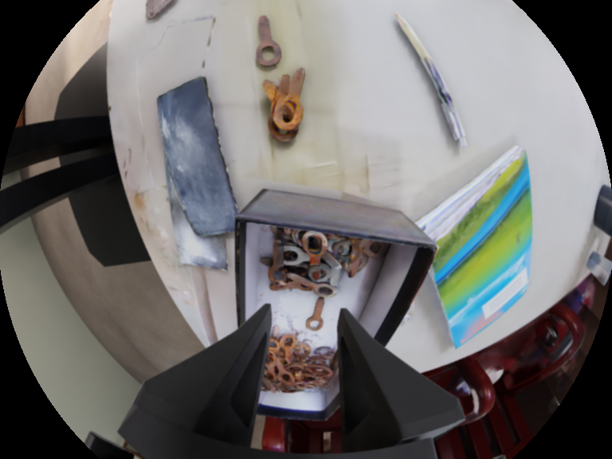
Operator: The pen at column 447, row 99 or the grey rectangular sheet at column 216, row 253, which one's closer? Reply in plain English.
Robot: The pen.
Operator: Tell me the distance between the camera and point column 182, row 367. Reply in plain English.
Robot: Roughly 4.3 centimeters from the viewpoint.
Operator: The notebook at column 484, row 245 farther than point column 290, row 97 by? Reply in plain English.
Robot: Something like 3.1 centimeters.
Operator: Work out how far point column 483, row 204 is from the camera's viewpoint. Reply in plain English.
Robot: Somewhere near 14.5 centimeters.
Operator: hey which is further back, point column 91, row 234 or point column 332, row 437
Reply in plain English.
Robot: Point column 332, row 437, I'd say.
